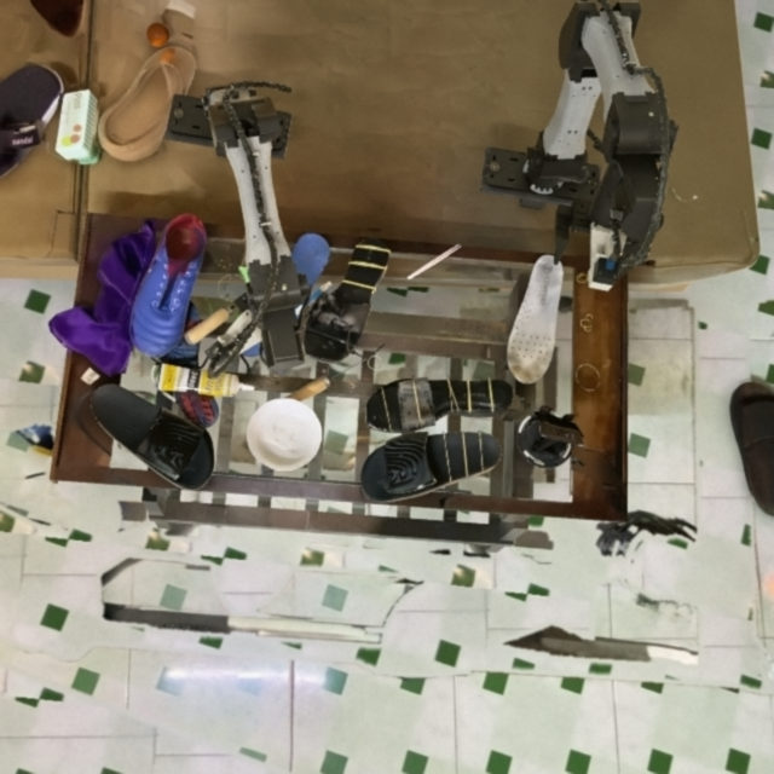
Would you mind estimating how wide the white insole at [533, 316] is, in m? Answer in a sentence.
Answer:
For the white insole at [533, 316], the width is 0.07 m.
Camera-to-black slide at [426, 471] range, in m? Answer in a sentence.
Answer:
The black slide at [426, 471] has a depth from the camera of 1.89 m.
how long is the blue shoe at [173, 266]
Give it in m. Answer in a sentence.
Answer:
The longest visible dimension of the blue shoe at [173, 266] is 0.25 m.
